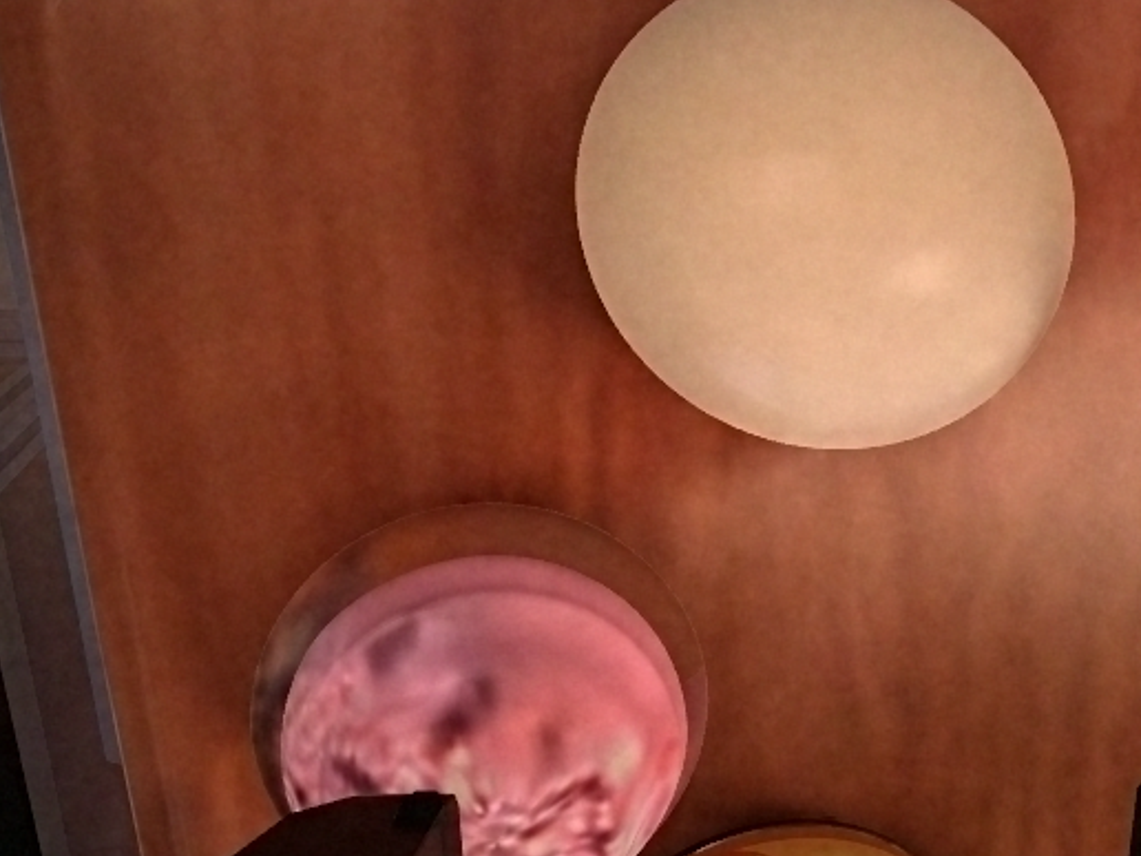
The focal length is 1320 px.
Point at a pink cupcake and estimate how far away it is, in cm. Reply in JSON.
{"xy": [507, 693], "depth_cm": 12.9}
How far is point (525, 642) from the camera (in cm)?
13.2
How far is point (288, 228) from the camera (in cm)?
15.5
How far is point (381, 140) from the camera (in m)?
0.153
